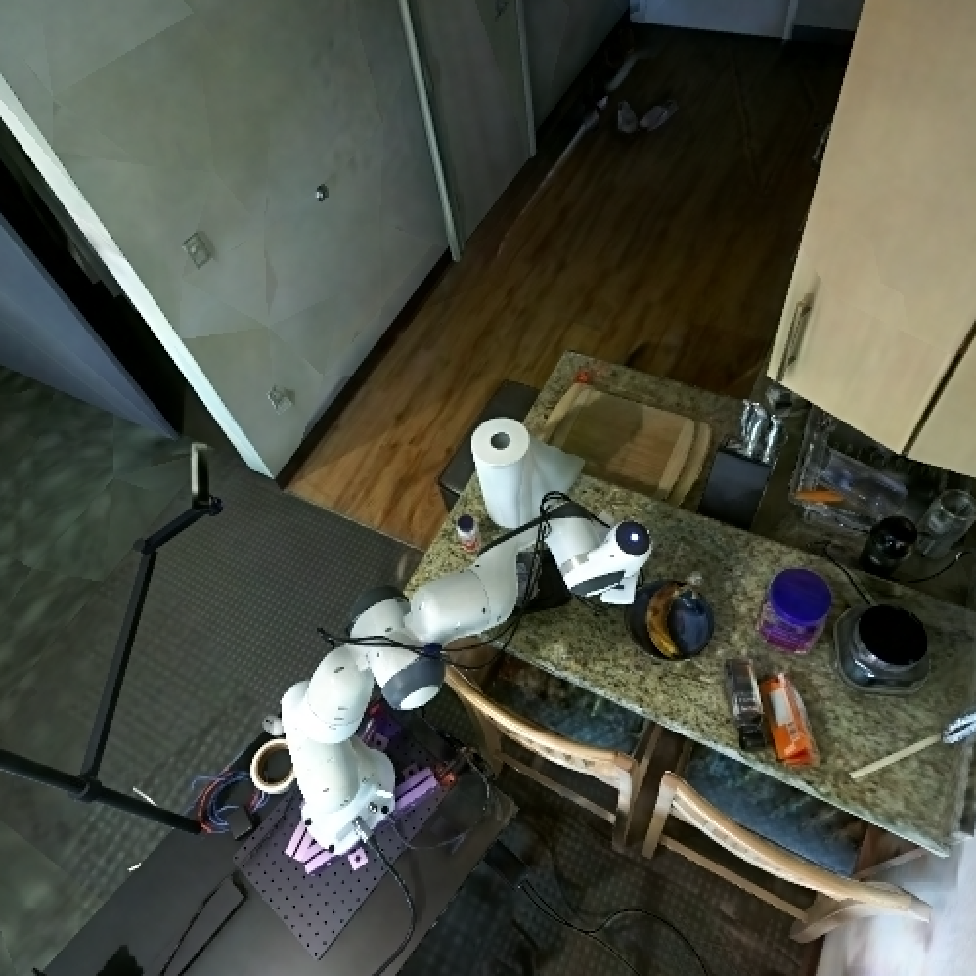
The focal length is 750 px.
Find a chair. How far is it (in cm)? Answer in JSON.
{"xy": [558, 728], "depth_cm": 190.1}
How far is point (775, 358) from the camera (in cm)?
140.6
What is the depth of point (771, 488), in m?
1.961
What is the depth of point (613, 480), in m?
2.002
